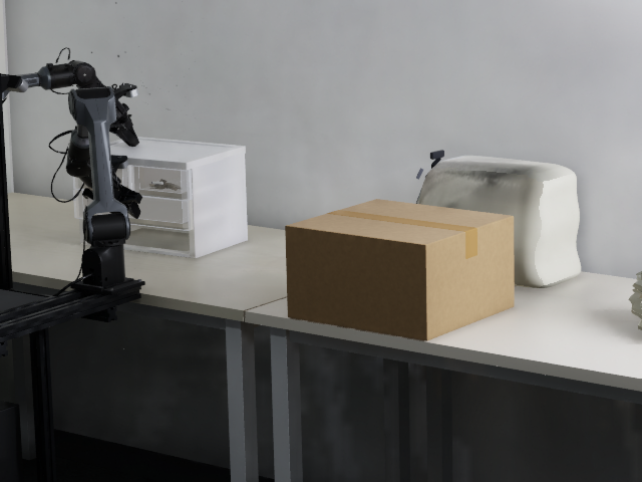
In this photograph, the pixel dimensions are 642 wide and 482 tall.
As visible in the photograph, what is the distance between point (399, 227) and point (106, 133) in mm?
719

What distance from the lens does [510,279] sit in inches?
177.70

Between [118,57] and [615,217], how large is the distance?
4.977 feet

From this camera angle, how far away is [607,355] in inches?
163.49

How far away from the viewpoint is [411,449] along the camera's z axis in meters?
5.247

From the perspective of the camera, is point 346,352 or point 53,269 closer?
point 53,269

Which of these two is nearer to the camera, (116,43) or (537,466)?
(537,466)

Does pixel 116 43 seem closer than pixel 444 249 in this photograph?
No

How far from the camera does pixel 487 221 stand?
4447 millimetres

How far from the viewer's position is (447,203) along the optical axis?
4793mm

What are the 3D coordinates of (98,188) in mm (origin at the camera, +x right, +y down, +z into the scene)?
(-489, -116, 4676)

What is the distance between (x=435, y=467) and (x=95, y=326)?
1194 millimetres

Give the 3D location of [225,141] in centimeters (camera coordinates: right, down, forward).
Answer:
(-24.5, -25.5, 542.9)

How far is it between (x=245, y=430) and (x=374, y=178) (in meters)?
0.803

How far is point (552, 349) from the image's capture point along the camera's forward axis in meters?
4.205

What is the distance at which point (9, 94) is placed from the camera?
5.876 m

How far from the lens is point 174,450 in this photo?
5747 mm
